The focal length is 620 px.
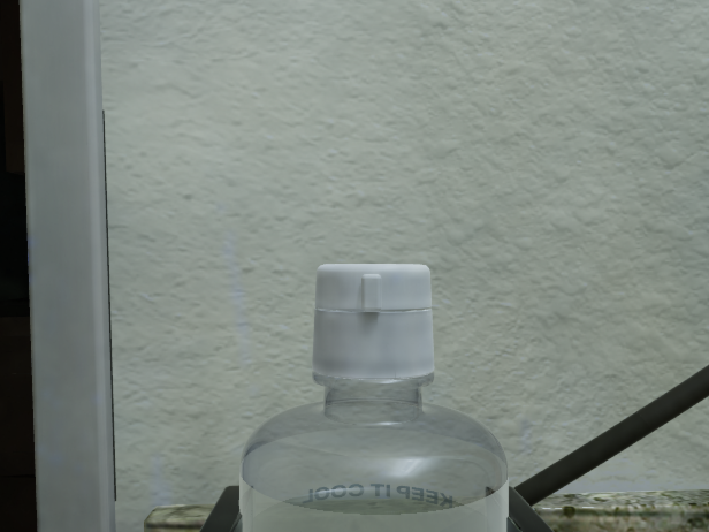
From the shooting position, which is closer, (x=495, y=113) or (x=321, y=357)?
(x=321, y=357)

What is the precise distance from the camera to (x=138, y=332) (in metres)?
0.31

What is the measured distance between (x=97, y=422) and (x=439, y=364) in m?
0.17

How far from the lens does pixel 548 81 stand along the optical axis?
0.31 m

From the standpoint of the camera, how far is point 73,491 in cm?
29.9

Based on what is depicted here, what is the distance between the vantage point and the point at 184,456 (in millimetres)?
309

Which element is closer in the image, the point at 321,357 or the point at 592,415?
the point at 321,357

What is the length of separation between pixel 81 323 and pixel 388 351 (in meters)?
0.23

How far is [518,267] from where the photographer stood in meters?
0.31

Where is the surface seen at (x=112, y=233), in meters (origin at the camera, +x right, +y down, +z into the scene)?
(-0.122, -0.016, 0.308)

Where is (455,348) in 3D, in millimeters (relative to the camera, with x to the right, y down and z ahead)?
(51, 41, 310)

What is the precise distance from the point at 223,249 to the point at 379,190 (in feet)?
0.27

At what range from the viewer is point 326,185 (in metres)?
0.31

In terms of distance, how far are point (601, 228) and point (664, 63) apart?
0.09 meters

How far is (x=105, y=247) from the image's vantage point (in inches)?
12.03

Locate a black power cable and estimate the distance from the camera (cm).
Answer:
(607, 442), 21.4 cm

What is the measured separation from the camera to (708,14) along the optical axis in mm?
309
